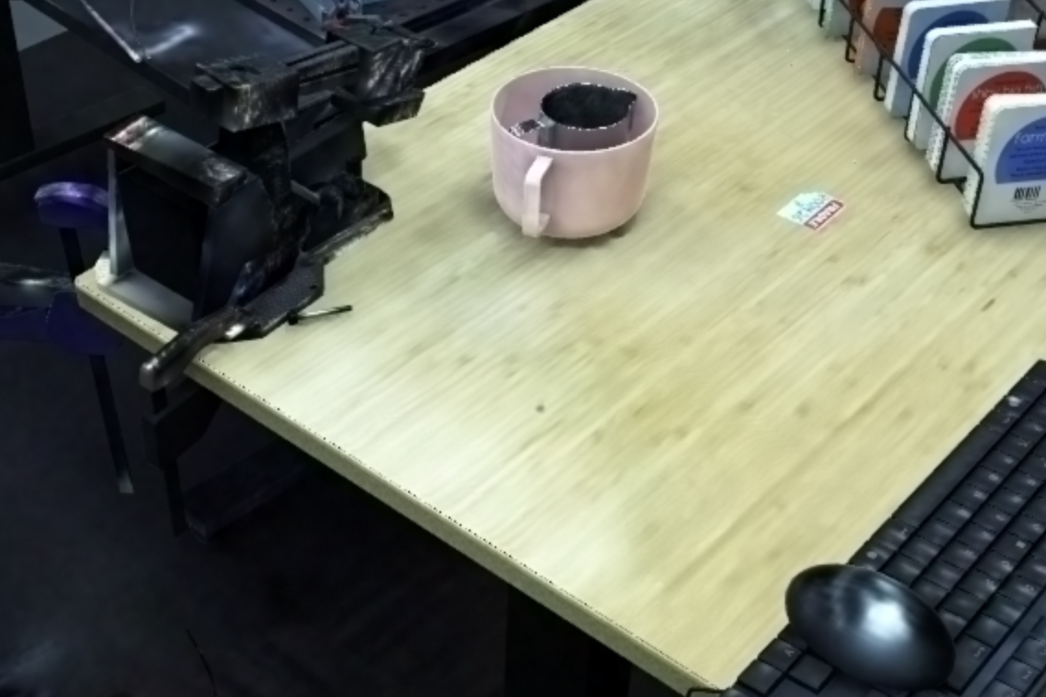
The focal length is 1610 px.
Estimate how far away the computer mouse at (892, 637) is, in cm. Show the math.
True size ~ 9.3 cm
Edges: (788, 585), (954, 668)
Size in pixels = sqrt((954 - 788)**2 + (668 - 585)**2) = 186 px
Distance from the camera = focal length * true size / size in pixels = 1610 * 9.3 / 186 = 80.5 cm
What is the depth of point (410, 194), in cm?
126.6
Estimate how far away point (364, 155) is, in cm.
124.3
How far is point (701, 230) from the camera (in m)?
1.238
